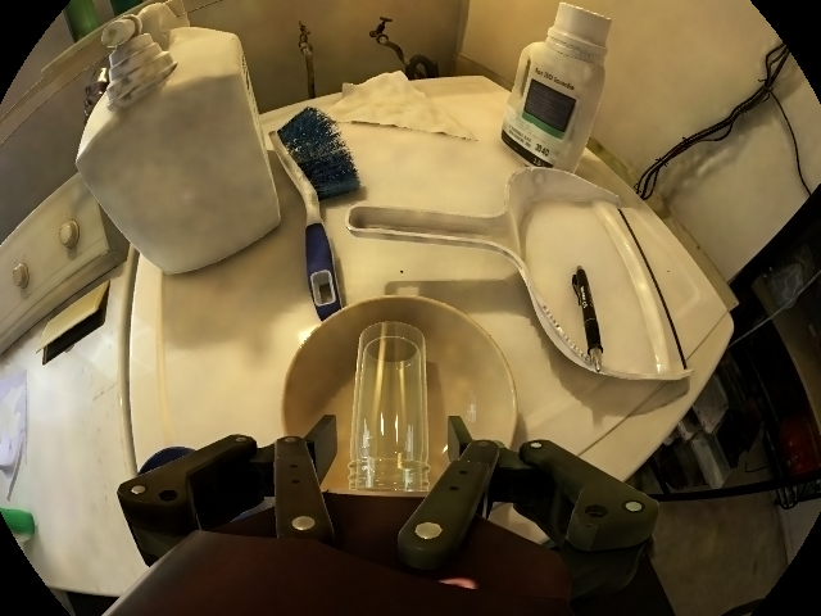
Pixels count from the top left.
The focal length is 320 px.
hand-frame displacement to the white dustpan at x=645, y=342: 23.6 cm to the right, 3.3 cm up, 9.2 cm forward
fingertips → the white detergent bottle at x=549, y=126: 36.2 cm
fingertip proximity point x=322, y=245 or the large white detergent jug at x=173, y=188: point x=322, y=245
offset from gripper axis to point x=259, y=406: 10.8 cm to the left, 1.1 cm down
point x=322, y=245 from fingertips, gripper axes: 6.8 cm to the left, 12.1 cm up, 11.1 cm forward
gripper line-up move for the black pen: 13.9 cm to the right, 5.4 cm up
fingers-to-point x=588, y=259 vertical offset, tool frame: 11.7 cm up
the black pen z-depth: 20.5 cm
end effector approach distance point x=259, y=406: 6.7 cm
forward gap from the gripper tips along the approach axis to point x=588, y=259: 13.8 cm
